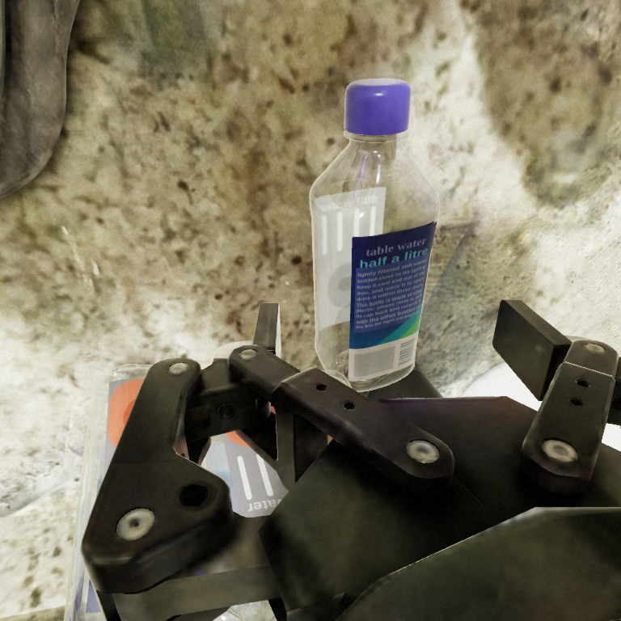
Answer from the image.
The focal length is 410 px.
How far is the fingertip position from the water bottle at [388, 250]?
~0.045 m
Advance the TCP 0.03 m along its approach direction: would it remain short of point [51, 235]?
yes
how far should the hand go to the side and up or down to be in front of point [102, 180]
left: 0.132 m; up: 0.046 m
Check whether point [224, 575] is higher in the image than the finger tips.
no
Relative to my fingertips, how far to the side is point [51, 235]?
left: 0.161 m
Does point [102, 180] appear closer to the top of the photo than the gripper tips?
yes
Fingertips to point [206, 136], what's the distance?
~0.125 m
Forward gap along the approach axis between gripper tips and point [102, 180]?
~0.055 m
